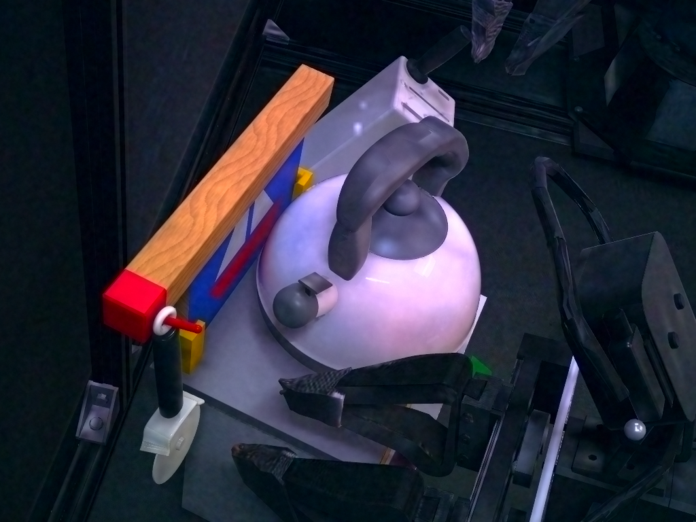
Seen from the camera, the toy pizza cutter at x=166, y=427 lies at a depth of 14.9in.
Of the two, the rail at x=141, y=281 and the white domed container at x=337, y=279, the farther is the white domed container.
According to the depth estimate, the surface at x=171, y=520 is 21.0in from the camera.
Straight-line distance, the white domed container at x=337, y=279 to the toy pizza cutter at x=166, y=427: 4.2in.
